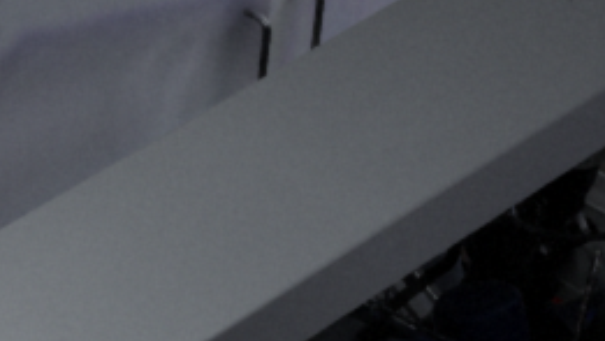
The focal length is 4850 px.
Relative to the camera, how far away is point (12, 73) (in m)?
4.044

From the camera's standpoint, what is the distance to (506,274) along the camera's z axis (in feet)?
15.972

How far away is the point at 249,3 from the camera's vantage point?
4312mm

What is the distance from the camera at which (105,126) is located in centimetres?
419.7
